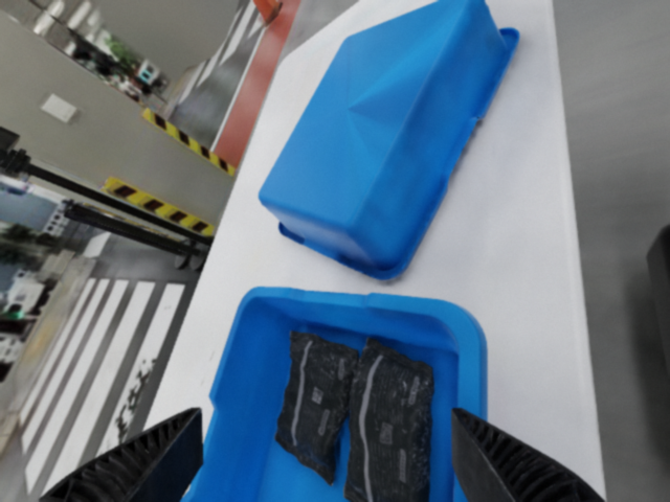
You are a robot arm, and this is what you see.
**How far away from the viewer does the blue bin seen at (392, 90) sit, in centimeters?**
27.1 cm

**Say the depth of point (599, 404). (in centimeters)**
65.4 cm

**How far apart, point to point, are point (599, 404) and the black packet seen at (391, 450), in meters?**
0.797 m

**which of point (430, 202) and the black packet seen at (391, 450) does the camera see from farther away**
point (430, 202)

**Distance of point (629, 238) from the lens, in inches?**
28.9 in

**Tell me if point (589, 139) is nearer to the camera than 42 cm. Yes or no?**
no

